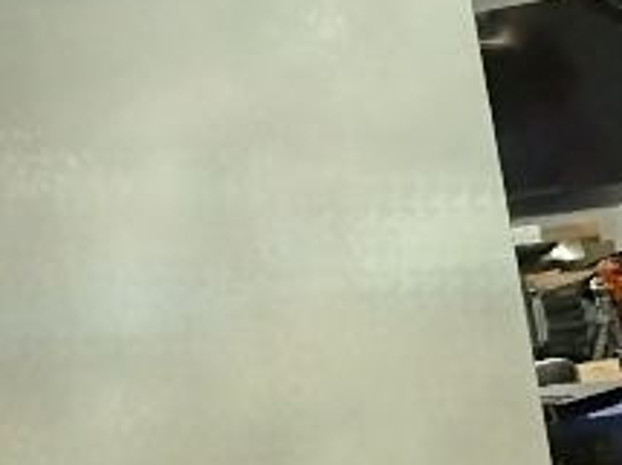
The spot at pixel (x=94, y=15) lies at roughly 528 mm from the camera.
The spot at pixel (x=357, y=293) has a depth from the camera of 492 mm.
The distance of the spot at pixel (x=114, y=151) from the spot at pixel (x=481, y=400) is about 228 mm.
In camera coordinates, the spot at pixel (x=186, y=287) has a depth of 509 mm.
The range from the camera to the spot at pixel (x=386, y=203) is 492 mm.
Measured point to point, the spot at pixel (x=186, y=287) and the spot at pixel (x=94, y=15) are 148 mm apart.
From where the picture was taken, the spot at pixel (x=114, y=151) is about 521 mm away.
